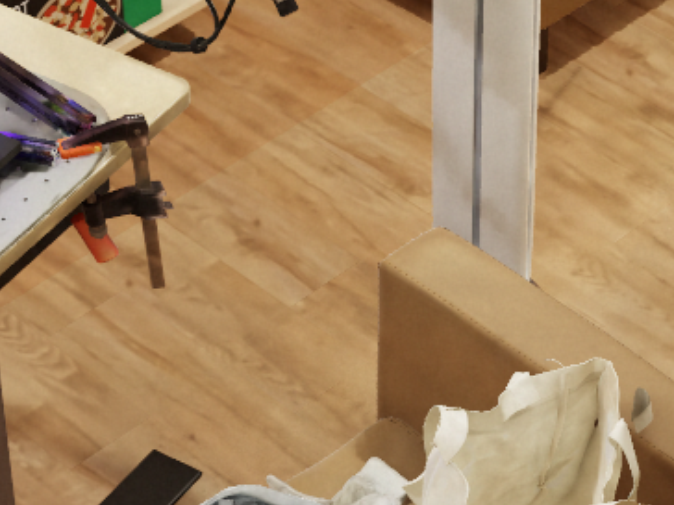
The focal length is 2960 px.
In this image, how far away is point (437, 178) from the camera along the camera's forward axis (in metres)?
3.70

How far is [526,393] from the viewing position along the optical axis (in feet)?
10.47

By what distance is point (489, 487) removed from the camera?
3337 mm

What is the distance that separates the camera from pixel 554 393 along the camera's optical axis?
10.561 feet

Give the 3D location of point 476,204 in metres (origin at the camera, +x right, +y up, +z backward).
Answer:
(0.177, 0.061, -3.730)

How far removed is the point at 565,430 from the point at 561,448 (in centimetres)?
3.3

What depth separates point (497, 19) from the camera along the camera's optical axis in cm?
352.3

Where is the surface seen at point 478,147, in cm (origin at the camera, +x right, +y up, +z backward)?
(17.6, 13.1, -366.4)

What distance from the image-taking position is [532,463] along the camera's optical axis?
3.31 meters

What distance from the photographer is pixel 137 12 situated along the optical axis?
4.80m

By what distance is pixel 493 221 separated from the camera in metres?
3.74

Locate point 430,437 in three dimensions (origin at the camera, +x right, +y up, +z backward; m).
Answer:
(0.102, -0.201, -3.211)

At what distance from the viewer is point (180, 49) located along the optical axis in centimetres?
306.2
